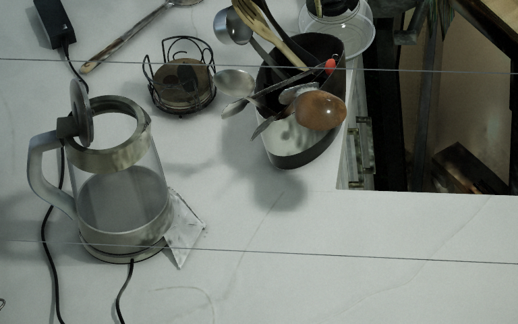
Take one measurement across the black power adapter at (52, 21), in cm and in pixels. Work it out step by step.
Actual size ≈ 4.9 cm
Opposite edges: (42, 26), (67, 15)
Apparent size = √((67 - 42)² + (26 - 15)²) = 27 px
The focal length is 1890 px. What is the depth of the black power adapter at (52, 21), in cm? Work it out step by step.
Distance = focal length × actual size / apparent size = 1890 × 4.9 / 27 = 343.0 cm
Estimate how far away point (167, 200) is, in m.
2.983
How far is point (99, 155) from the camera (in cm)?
283.3
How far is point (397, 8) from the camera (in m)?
3.432
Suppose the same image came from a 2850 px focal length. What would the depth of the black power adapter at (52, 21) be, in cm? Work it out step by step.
Distance = focal length × actual size / apparent size = 2850 × 4.9 / 27 = 517.2 cm
